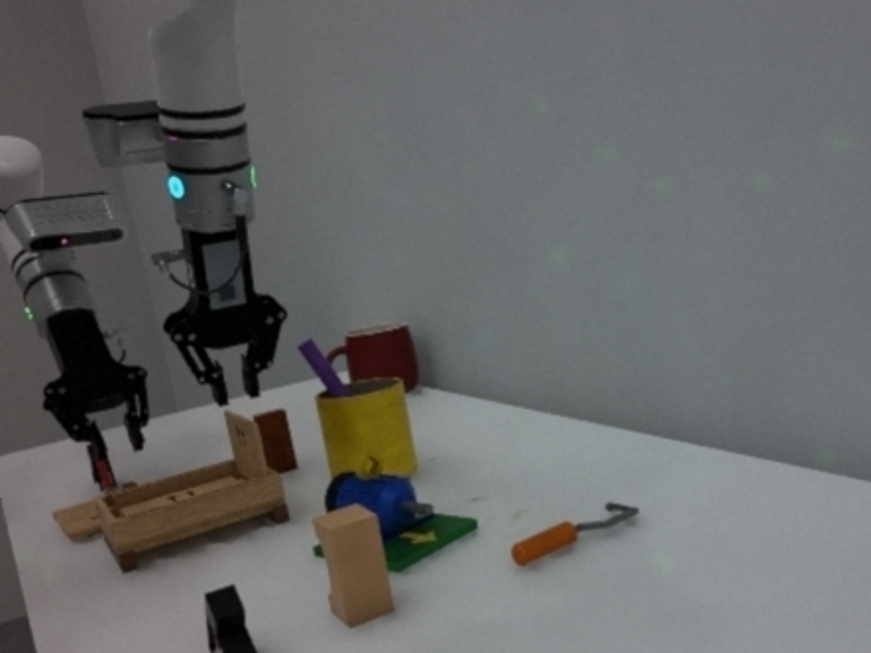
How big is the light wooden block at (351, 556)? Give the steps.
Actual size ~ 6.5 cm
Endpoints: (342, 507), (365, 622)
Size in the image = sqrt((365 - 342)**2 + (622 - 507)**2) = 117 px
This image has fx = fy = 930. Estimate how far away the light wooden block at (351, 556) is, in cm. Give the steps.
Depth = focal length * actual size / size in the image = 930 * 6.5 / 117 = 51.7 cm
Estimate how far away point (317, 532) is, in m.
0.530
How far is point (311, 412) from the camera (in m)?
1.152
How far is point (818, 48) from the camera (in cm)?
57.9
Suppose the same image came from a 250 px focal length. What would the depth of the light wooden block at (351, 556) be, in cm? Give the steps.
Depth = focal length * actual size / size in the image = 250 * 6.5 / 117 = 13.9 cm
